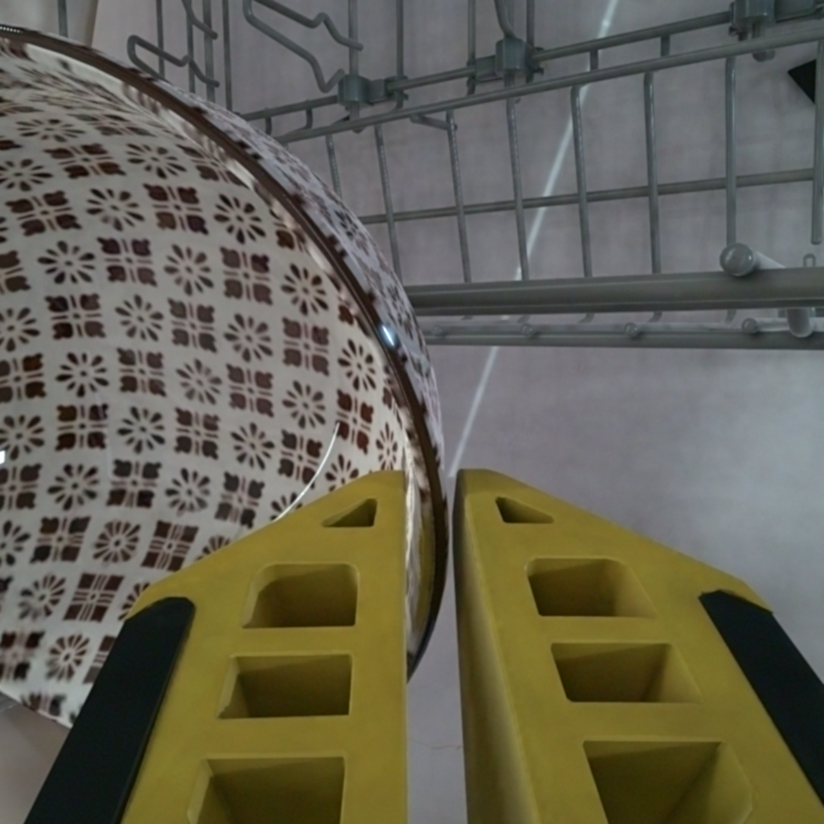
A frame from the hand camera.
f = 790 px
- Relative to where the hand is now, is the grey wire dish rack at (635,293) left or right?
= right
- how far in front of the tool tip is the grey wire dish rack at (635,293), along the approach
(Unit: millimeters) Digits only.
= 35
